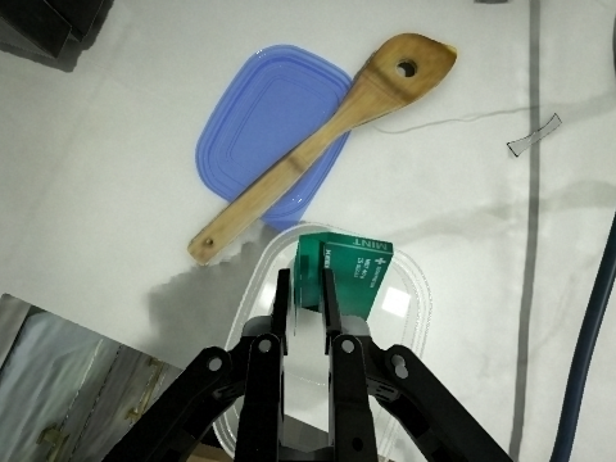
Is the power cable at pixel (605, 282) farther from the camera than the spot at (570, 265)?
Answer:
Nope.
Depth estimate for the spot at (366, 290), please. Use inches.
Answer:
About 6.7 inches.
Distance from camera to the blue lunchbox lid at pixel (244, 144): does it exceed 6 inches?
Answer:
Yep.
